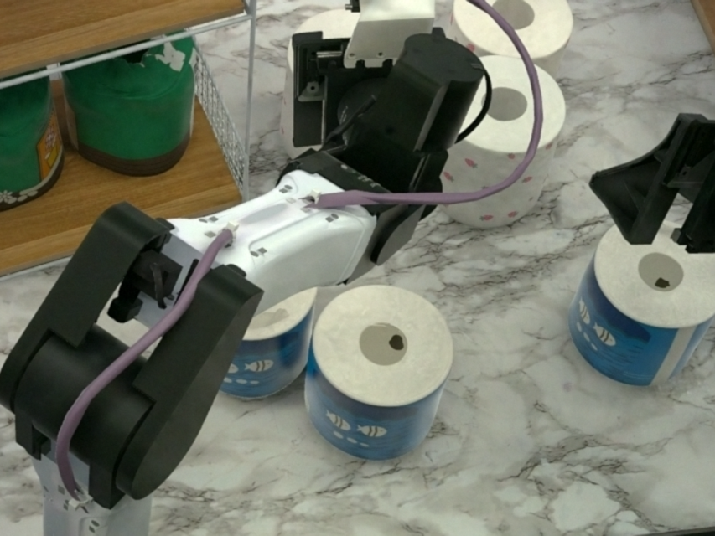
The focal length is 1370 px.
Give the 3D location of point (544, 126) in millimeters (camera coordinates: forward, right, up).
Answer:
(1199, 164, 124)

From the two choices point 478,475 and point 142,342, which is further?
point 478,475

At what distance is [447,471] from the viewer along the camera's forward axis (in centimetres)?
114.1

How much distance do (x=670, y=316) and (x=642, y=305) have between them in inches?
0.98

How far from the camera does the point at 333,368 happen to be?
3.499ft

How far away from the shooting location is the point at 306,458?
1.136 metres

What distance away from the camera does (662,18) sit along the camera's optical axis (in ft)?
4.724

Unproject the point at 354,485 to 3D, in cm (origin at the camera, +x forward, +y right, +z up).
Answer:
(112.7, -0.2, -17.9)

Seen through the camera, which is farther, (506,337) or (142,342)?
(506,337)

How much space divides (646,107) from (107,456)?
2.766 feet

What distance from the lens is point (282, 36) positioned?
1379mm

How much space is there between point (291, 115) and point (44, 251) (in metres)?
0.252

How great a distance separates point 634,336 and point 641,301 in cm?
3.1

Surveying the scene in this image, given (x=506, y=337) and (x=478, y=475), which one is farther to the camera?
(x=506, y=337)

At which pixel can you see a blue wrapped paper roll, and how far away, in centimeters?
[366,362], 107.2 centimeters

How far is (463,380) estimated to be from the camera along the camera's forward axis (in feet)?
3.899

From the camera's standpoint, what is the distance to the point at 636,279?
113.9cm

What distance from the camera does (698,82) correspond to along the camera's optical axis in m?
1.397
